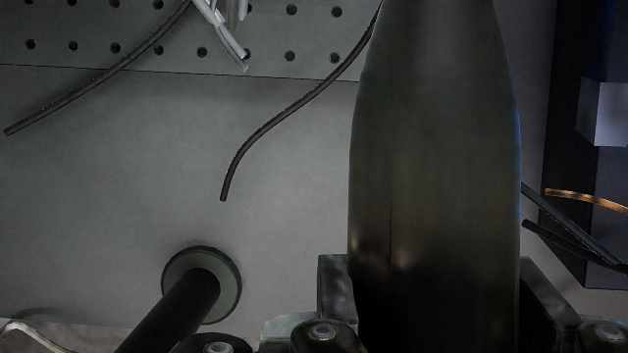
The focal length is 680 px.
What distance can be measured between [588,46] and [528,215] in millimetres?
120

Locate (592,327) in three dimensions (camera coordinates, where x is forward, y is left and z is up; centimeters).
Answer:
(12.6, -5.1, -2.8)

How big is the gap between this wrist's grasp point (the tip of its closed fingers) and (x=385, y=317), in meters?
0.032

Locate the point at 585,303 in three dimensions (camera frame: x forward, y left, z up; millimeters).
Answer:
(416, -166, -78)

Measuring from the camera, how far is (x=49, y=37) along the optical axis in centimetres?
39.4

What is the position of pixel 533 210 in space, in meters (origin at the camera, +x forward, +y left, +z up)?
(0.407, -0.131, -0.020)

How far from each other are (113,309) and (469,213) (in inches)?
13.93

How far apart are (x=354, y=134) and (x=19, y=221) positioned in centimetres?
34.7

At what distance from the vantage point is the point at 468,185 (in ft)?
0.451

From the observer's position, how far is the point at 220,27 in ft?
1.252

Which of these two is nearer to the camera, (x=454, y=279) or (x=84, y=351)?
(x=454, y=279)

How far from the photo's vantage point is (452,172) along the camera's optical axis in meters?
0.137

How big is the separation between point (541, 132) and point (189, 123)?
0.686 feet

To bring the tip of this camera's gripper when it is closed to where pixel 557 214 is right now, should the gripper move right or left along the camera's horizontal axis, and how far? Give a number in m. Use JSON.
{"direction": "right", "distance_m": 0.081}

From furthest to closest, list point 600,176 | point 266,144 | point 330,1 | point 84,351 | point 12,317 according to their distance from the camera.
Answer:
point 84,351
point 12,317
point 266,144
point 330,1
point 600,176

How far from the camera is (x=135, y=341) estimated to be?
317mm

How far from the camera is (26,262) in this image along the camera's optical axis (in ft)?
1.445

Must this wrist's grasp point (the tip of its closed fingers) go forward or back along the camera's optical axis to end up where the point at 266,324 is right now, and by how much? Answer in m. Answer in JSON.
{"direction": "back", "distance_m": 0.034}

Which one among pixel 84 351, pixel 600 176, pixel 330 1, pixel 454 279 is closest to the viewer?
pixel 454 279

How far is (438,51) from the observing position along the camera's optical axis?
14.0 centimetres

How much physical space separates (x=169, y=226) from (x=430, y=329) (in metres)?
0.312

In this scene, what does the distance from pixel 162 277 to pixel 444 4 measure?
32.3cm

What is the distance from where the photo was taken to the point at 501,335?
0.141 m

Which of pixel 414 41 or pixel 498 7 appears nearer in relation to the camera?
pixel 414 41

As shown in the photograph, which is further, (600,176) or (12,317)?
(12,317)

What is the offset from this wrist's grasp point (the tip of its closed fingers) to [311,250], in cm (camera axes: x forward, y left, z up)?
(25.3, 2.8, -1.7)

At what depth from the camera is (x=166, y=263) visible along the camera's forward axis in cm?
43.3
